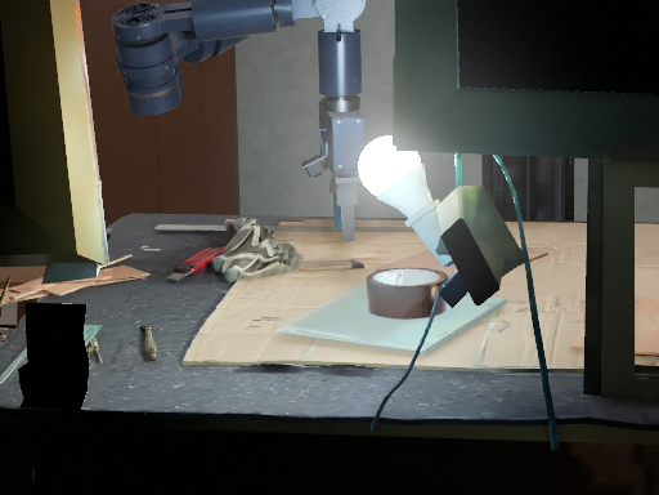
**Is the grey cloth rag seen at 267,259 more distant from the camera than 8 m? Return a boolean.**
False

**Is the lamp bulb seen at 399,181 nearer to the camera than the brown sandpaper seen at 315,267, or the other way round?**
The lamp bulb.

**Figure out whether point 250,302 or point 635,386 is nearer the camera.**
Point 635,386.

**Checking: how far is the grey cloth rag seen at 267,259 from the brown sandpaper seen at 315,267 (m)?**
0.07 m.

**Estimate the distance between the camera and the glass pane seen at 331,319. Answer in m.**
3.10 m.

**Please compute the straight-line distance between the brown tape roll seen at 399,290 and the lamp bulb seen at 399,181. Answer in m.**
0.37 m.

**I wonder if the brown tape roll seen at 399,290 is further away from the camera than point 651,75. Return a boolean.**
True

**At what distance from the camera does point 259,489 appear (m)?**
2.89 m.

